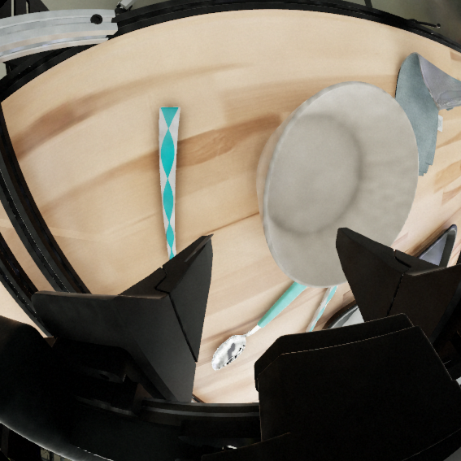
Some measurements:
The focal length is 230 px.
Image vertical correction to aim the fingers at the spoon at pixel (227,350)	Down
fingertip plane to the beige bowl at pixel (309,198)	11 centimetres
measured fingertip distance to the spot at pixel (240,265)	12 centimetres
depth at the spot at pixel (139,258)	18 centimetres
side shift to align with the spot at pixel (39,93)	Left: 17 centimetres
